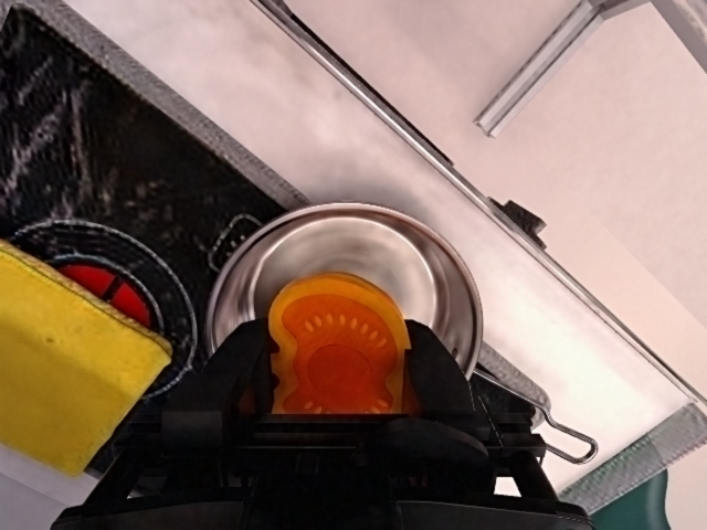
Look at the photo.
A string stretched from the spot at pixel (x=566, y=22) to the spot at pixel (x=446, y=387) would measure 26 inches.
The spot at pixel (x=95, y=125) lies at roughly 5 inches from the camera.
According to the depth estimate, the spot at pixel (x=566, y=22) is 22 inches from the camera.
